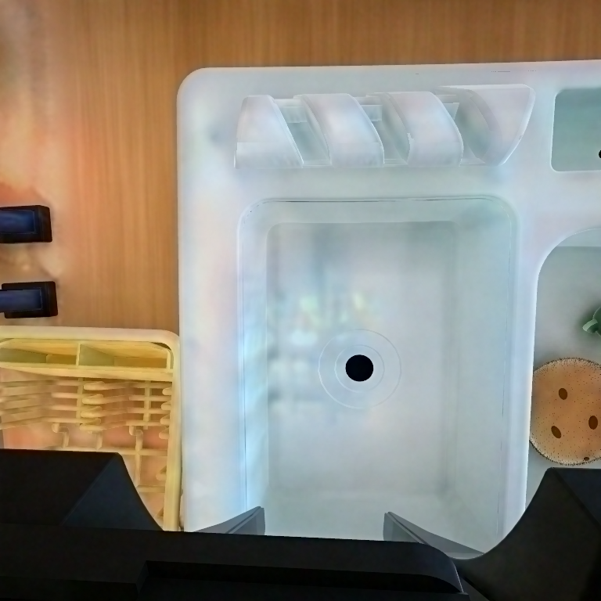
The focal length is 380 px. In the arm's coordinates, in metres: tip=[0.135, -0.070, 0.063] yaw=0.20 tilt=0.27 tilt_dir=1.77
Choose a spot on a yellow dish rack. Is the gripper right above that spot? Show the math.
Yellow dish rack: pixel (43, 358)
Going straight down, the gripper lands at: (323, 424)
Error right in the picture ≈ -0.197 m
Error up in the picture ≈ 0.032 m
Picture right, in the arm's axes = (cos(yaw), sin(yaw)) = (cos(0.20), sin(0.20)) = (0.980, 0.199)
Picture up, in the arm's axes = (-sin(yaw), cos(yaw)) = (-0.199, 0.980)
Move = error right · picture right + error up · picture up = -0.197 · (0.980, 0.199) + 0.032 · (-0.199, 0.980) = (-0.199, -0.008) m
New position = tip + move = (0.135, -0.070) + (-0.199, -0.008) = (-0.064, -0.078) m
Length of the move = √((-0.199)² + (-0.008)²) = 0.199 m
Lined up (within 0.02 m)? 0.199 ≥ 0.02, so no
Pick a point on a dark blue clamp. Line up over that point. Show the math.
Dark blue clamp: pixel (43, 302)
Going straight down, the gripper lands at: (323, 424)
Error right in the picture ≈ -0.191 m
Error up in the picture ≈ 0.070 m
Picture right, in the arm's axes = (cos(yaw), sin(yaw)) = (cos(0.20), sin(0.20)) = (0.980, 0.199)
Picture up, in the arm's axes = (-sin(yaw), cos(yaw)) = (-0.199, 0.980)
Move = error right · picture right + error up · picture up = -0.191 · (0.980, 0.199) + 0.070 · (-0.199, 0.980) = (-0.201, 0.031) m
New position = tip + move = (0.135, -0.070) + (-0.201, 0.031) = (-0.066, -0.039) m
Length of the move = √((-0.201)² + 0.031²) = 0.203 m
Lined up to begin with (within 0.02 m)? 0.203 ≥ 0.02, so no
